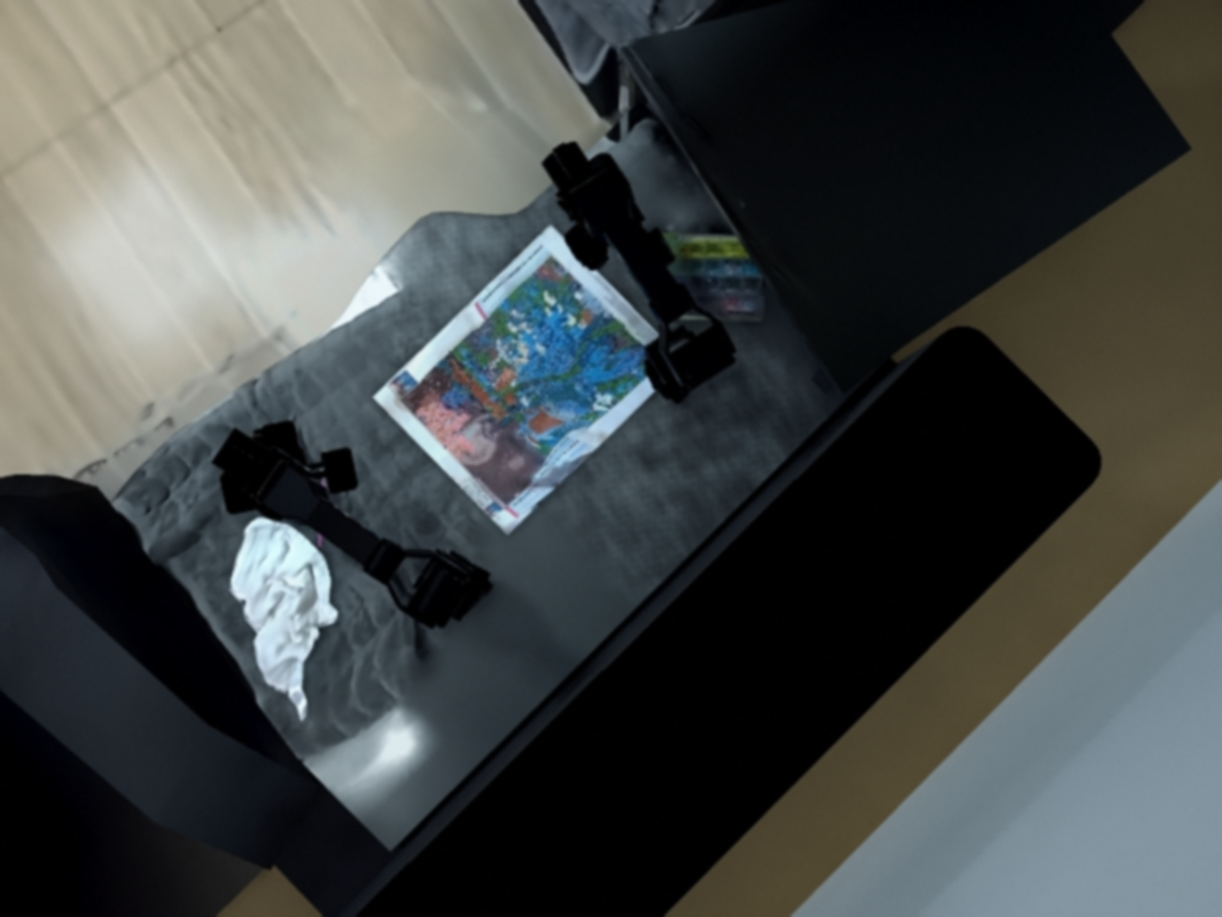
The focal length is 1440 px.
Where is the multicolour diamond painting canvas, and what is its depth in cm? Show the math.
Pixel: (529, 328)
Edge pixels: (440, 466), (617, 292)
Size in pixels = sqrt((617 - 440)**2 + (466 - 292)**2) = 248 px
Actual size ~ 38.6 cm
Distance from the camera = focal length * actual size / size in pixels = 1440 * 38.6 / 248 = 224.1 cm
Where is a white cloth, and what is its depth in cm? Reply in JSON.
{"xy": [284, 575], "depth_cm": 220.9}
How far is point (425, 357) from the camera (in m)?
2.24
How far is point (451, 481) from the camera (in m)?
2.24
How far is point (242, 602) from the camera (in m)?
2.21
